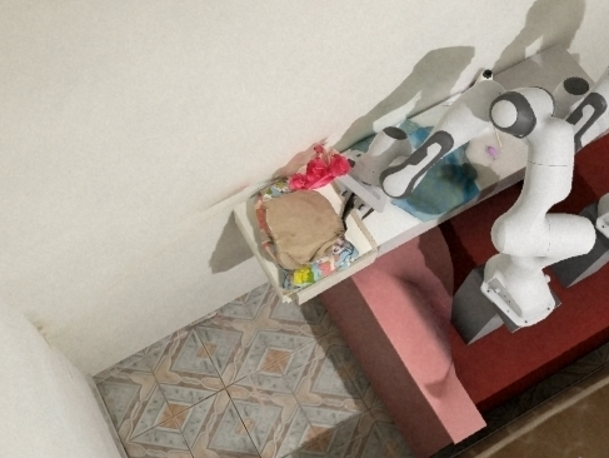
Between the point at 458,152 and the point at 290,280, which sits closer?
the point at 290,280

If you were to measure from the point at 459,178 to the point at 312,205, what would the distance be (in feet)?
1.604

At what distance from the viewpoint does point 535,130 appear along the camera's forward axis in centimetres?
199.6

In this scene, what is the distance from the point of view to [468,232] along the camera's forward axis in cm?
296.3

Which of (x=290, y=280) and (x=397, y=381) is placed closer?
(x=290, y=280)

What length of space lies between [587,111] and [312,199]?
80.5 centimetres

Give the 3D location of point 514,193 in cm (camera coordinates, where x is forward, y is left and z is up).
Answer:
(303.0, -78.2, 13.6)

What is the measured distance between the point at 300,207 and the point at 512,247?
25.25 inches

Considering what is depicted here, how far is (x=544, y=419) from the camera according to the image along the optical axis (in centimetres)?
246.0

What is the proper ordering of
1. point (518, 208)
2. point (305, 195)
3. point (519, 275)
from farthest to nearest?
point (305, 195) → point (519, 275) → point (518, 208)

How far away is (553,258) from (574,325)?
83.4 centimetres

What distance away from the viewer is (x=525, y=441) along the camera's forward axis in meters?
2.431

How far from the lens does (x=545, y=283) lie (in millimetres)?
2321

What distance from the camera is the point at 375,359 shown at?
2.956 m

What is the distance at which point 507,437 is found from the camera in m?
2.441

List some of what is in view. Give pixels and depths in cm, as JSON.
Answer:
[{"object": "floral folded cloth", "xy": [293, 283], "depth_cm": 234.7}, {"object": "artificial flowers", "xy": [329, 163], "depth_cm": 232.4}, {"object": "beige folded cloth", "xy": [301, 215], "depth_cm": 237.5}]

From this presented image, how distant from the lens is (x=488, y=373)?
2774mm

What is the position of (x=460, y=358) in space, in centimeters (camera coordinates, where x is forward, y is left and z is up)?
(278.9, -53.1, -43.9)
